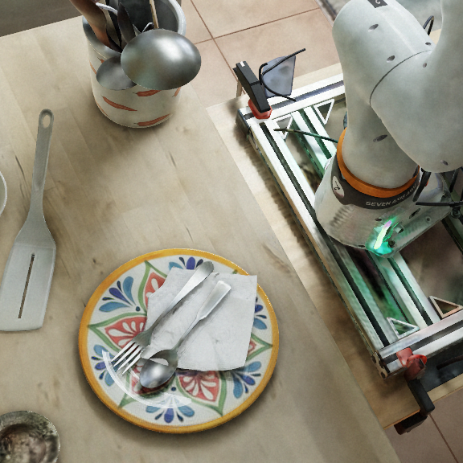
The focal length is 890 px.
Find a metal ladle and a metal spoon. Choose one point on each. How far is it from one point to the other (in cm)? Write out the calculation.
Metal ladle: at (168, 71), depth ≈ 109.1 cm
Metal spoon: at (151, 368), depth ≈ 120.0 cm
Gap across the image ≈ 38.2 cm
Depth gap = 120.0 - 109.1 = 10.9 cm
Distance = √(gap across the image² + depth gap²) = √(38.2² + 10.9²) = 39.7 cm
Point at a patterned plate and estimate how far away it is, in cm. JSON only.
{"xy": [109, 325], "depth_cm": 121.5}
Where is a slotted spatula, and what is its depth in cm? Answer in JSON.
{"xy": [9, 309], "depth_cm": 120.7}
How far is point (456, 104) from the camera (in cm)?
104.2
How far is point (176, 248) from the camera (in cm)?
128.2
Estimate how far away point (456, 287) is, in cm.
143.4
